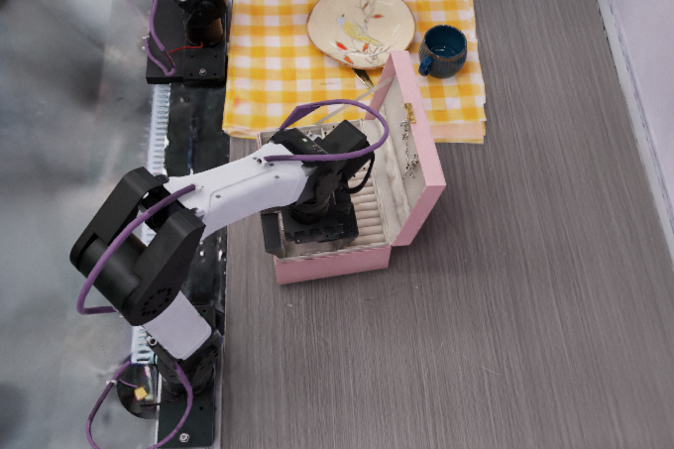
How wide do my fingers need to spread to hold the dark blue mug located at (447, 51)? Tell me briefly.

About 0.09 m across.

